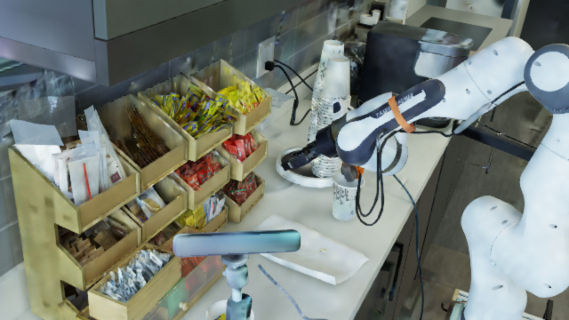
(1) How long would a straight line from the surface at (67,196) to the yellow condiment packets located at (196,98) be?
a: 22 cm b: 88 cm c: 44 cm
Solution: c
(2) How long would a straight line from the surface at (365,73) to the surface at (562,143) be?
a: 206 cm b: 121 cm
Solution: b
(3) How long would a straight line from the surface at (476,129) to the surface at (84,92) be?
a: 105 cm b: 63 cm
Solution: a
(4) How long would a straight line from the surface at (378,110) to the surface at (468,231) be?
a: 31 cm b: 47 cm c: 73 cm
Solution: a
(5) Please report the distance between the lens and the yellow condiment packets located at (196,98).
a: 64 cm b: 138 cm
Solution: b
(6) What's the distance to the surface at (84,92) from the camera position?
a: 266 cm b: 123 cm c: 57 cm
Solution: b
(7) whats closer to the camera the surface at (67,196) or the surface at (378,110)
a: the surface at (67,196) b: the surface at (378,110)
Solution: a
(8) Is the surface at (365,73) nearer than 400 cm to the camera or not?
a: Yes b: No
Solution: a
